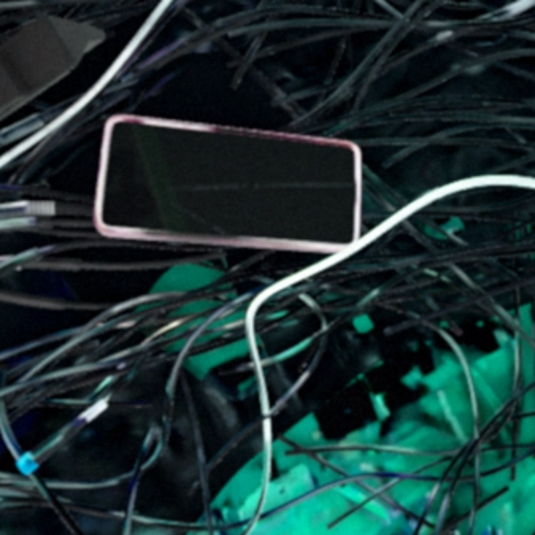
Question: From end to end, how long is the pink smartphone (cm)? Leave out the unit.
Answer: 16.3

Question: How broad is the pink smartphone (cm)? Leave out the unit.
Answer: 7.7

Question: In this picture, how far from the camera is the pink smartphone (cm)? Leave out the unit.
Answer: 36.0

